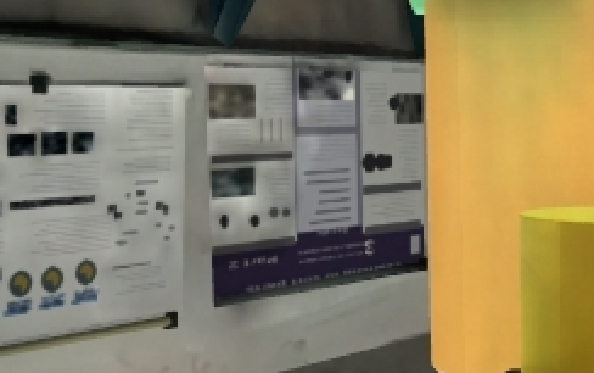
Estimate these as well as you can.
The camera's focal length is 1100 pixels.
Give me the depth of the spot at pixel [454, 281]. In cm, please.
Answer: 21.7
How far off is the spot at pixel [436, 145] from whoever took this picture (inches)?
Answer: 8.7
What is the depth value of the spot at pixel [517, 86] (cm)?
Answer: 20.7
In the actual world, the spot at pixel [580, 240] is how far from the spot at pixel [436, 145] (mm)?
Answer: 85
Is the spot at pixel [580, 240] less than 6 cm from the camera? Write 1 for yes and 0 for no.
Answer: 0
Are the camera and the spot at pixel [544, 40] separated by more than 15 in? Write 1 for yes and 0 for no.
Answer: 0
